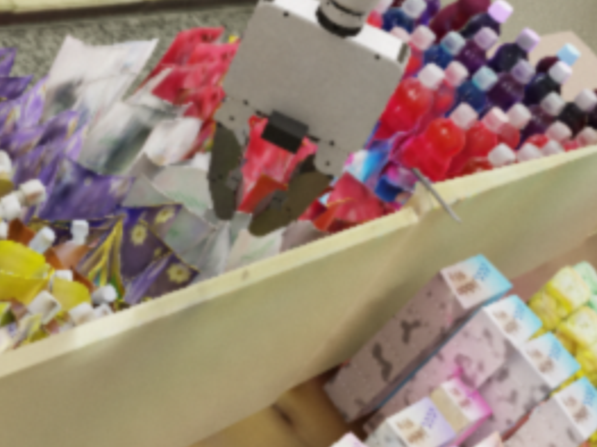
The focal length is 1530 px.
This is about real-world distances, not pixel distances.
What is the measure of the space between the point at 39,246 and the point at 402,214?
1.416 feet

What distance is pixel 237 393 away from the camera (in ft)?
5.573

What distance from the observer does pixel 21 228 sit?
1.490 meters

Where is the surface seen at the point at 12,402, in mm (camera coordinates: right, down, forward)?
(-224, 141, 1192)

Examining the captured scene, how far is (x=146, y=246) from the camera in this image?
1606 mm

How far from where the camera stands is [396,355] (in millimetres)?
1883

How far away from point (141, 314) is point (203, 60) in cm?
76.0

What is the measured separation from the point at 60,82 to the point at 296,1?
45.2cm

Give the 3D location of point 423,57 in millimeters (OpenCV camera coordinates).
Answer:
(184, -246, 2278)

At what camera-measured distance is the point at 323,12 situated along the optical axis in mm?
1440

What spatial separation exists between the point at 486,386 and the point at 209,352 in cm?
48.4

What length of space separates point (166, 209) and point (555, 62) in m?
1.115

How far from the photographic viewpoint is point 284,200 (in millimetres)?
1604

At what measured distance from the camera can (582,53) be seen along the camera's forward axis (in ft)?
11.282

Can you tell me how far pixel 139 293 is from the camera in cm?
160.3

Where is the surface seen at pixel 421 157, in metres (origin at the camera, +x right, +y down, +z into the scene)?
(0.171, -0.093, 2.166)

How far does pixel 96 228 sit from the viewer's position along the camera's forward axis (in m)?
1.592
